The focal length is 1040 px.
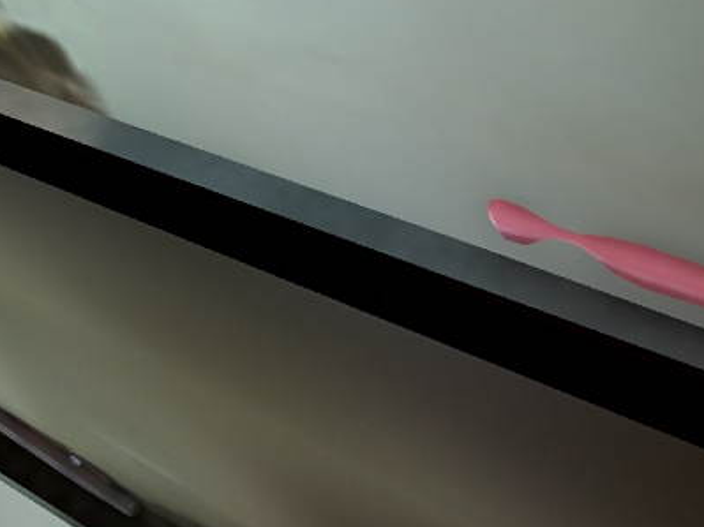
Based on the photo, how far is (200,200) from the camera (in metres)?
0.28

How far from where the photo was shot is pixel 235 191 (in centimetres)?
27.0

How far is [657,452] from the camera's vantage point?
265 millimetres

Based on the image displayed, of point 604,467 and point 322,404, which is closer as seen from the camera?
point 604,467

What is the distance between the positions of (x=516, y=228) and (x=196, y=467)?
37.4cm

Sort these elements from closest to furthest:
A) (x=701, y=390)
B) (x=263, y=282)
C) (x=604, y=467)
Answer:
(x=701, y=390)
(x=604, y=467)
(x=263, y=282)

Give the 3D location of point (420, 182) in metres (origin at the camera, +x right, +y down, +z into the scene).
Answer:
(0.015, -0.018, 0.236)

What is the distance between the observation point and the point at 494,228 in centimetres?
23.3

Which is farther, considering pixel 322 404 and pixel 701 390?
pixel 322 404

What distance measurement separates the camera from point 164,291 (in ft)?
1.25

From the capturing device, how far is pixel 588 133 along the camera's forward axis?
0.635 ft

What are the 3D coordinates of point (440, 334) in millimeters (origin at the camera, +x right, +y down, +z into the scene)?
(22, 18, 259)

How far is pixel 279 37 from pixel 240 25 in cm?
1.1

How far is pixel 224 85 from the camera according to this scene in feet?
0.82

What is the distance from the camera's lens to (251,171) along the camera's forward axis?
273mm

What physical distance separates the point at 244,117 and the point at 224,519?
40.6 cm

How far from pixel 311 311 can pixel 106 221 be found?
9.0 centimetres

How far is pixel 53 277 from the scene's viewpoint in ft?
1.47

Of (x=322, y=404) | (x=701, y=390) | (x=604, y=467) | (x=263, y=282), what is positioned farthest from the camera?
(x=322, y=404)

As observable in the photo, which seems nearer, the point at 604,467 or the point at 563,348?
the point at 563,348

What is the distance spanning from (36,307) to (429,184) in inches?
12.62

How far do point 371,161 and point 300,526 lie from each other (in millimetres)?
322

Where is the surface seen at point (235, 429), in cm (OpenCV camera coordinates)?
(-5.2, 7.4, 46.1)
